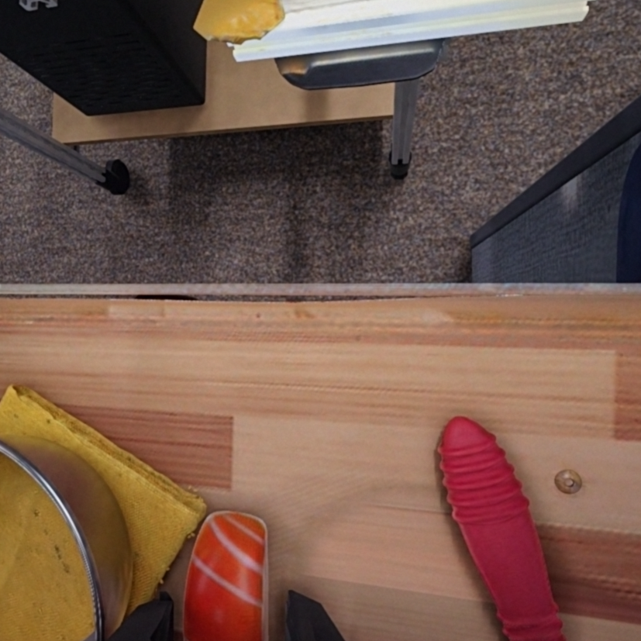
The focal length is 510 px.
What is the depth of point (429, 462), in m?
0.183
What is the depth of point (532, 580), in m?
0.160
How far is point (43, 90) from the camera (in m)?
0.851
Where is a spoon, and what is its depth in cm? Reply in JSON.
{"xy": [508, 528], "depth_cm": 16.3}
